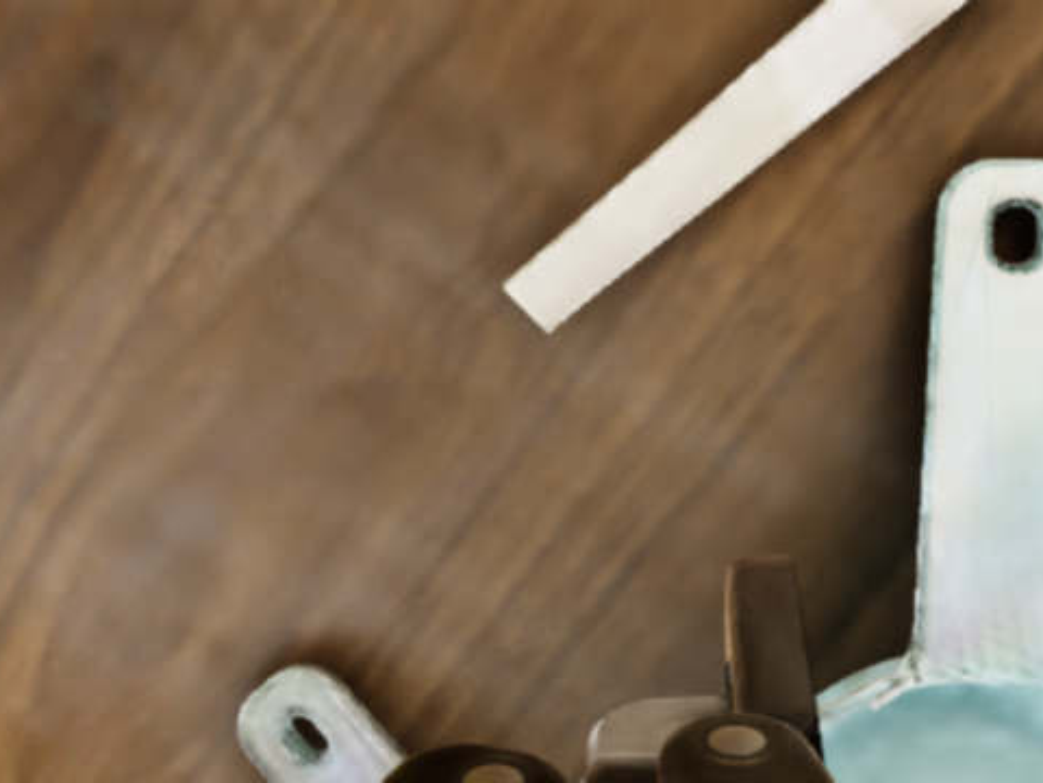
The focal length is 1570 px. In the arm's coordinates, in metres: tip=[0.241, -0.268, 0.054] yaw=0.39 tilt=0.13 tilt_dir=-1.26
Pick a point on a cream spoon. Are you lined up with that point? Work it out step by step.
Cream spoon: at (783, 109)
Where the gripper would land: (885, 343)
Offset right in the picture: about -0.017 m
Offset up in the picture: about 0.038 m
Picture right, in the arm's axes = (cos(yaw), sin(yaw)) = (cos(0.39), sin(0.39)) = (0.925, 0.380)
Picture up, in the arm's axes = (-sin(yaw), cos(yaw)) = (-0.380, 0.925)
Move = offset right * picture right + offset up * picture up = -0.017 * (0.925, 0.380) + 0.038 * (-0.380, 0.925) = (-0.030, 0.029) m
Target = tip + move = (0.241, -0.268) + (-0.030, 0.029) = (0.211, -0.239) m
Length of the move = sqrt((-0.030)^2 + 0.029^2) = 0.042 m
Lined up (within 0.02 m)? 0.042 >= 0.02, so no
